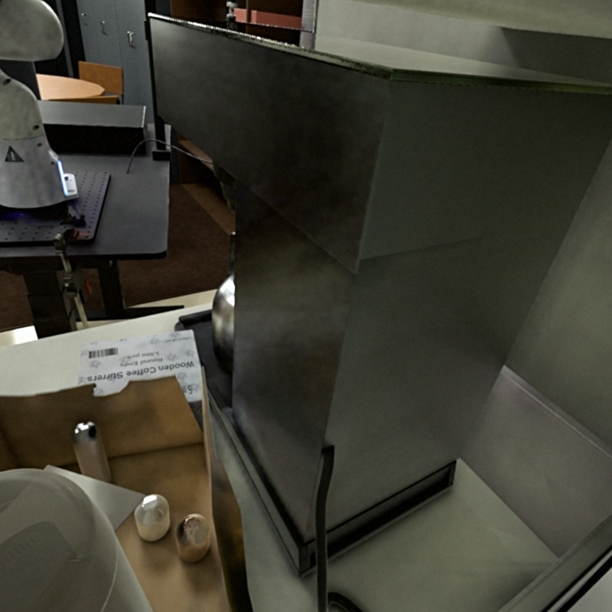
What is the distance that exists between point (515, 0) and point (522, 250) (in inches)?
7.78

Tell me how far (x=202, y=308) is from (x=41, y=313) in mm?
504

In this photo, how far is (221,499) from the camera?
1.156 ft

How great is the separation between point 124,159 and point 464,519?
1.43 metres

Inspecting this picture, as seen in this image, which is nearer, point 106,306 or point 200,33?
point 200,33

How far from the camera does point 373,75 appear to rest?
0.20m

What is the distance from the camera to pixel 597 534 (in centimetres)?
32.6

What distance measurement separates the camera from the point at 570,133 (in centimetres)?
27.9

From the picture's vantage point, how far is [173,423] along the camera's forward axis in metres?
0.51

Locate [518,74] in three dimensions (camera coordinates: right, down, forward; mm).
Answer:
(133, -145, 268)

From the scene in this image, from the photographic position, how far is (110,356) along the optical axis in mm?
563

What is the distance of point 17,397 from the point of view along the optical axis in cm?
42.8

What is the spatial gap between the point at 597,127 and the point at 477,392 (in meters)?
0.25

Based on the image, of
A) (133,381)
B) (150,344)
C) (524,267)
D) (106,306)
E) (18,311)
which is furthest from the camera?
(18,311)

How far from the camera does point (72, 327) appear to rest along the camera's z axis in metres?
1.08

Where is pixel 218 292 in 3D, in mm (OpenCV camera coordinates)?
(-126, -20, 621)

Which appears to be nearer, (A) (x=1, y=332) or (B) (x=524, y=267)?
(B) (x=524, y=267)
